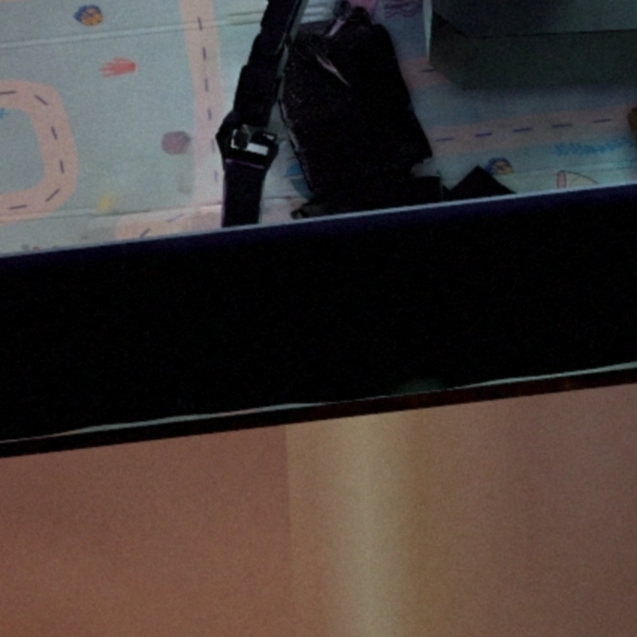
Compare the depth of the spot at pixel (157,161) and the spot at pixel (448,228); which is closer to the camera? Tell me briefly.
The spot at pixel (448,228), it seems.
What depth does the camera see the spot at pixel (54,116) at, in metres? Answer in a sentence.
That's 4.84 metres.
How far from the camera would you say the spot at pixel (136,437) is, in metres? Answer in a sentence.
Its depth is about 4.60 metres.
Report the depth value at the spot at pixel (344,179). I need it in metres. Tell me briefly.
Maybe 4.74 metres.
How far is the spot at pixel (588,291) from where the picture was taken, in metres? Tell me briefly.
4.35 metres or so.
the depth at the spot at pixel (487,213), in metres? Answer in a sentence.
It's roughly 3.95 metres from the lens.
